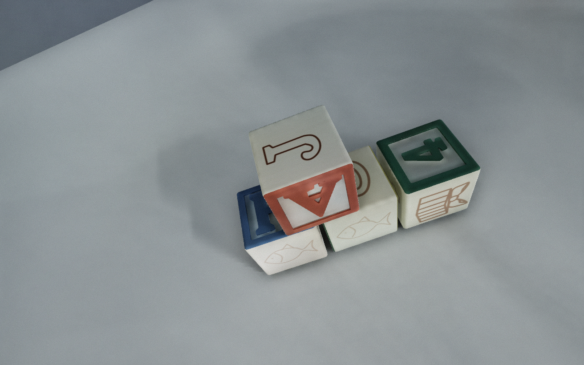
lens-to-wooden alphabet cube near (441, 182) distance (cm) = 12.1
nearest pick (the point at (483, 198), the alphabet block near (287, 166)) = alphabet block near (287, 166)
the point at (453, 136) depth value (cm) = 13.1
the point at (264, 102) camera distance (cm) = 22.2
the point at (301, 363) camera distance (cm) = 12.5
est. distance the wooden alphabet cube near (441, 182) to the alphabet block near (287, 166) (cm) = 6.1
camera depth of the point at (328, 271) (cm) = 14.4
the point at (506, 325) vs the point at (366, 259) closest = point at (506, 325)
